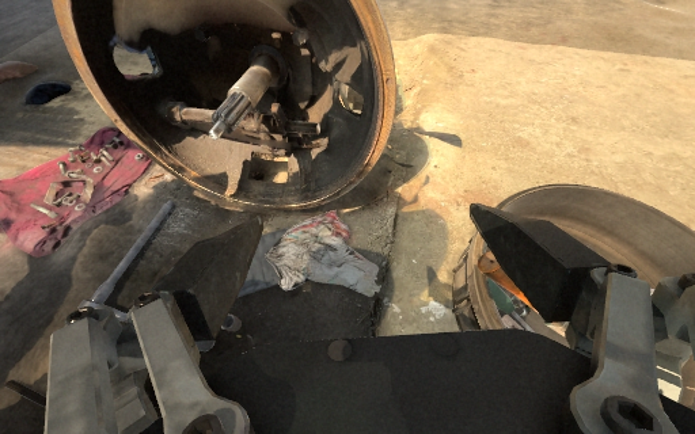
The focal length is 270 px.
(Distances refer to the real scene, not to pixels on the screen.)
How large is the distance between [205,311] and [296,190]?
0.555m

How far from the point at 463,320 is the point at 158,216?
680mm

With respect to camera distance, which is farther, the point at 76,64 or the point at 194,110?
the point at 194,110

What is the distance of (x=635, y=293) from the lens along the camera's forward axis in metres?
0.051

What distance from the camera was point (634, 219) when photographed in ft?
1.439

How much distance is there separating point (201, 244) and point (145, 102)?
1.915ft

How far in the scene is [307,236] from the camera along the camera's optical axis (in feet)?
1.846

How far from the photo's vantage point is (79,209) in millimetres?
647

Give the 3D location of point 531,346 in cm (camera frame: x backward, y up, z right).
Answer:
(-4.9, -2.4, 3.3)

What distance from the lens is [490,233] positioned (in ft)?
0.362

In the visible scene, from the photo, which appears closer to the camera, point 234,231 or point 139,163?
point 234,231

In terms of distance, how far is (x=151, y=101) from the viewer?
522mm

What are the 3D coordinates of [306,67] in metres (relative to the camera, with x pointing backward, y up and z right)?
(-0.554, 0.310, -0.086)

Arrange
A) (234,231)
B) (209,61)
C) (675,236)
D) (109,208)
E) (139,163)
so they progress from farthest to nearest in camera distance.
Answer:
(139,163) → (109,208) → (209,61) → (675,236) → (234,231)

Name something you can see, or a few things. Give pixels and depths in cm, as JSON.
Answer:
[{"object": "dark blue cloth", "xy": [38, 98], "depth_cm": 86.4}, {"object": "crumpled reddish cloth", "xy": [110, 181], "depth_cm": 69.8}, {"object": "reddish-brown rag", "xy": [10, 67], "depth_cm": 95.9}, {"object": "dirty white rag", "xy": [325, 240], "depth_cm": 56.8}]

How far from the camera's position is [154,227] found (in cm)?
61.7

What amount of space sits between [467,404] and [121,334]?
0.079 meters

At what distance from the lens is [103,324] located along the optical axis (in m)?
0.062
